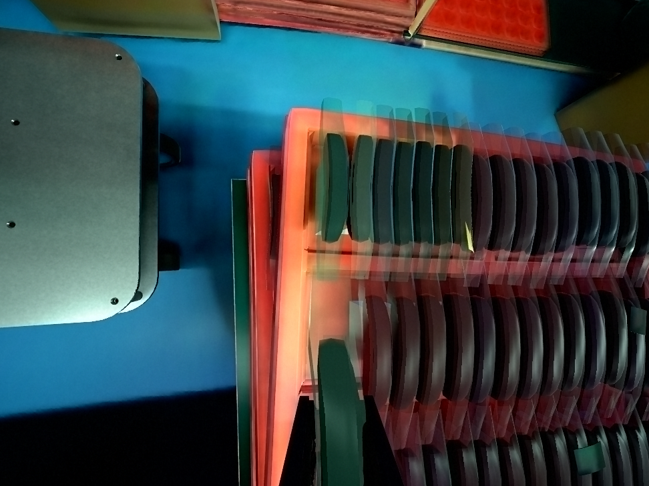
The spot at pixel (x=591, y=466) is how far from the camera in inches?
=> Close to 8.8in.
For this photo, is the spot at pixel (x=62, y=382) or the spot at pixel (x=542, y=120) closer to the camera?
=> The spot at pixel (x=62, y=382) sits closer.
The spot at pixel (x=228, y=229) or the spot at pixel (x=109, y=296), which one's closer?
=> The spot at pixel (x=109, y=296) is closer to the camera.
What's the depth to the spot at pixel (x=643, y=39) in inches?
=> I'd say 42.5in.
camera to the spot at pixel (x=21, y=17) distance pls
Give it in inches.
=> It's roughly 31.7in from the lens.
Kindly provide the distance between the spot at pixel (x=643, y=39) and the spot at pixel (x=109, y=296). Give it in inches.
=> Somewhere around 77.4in.
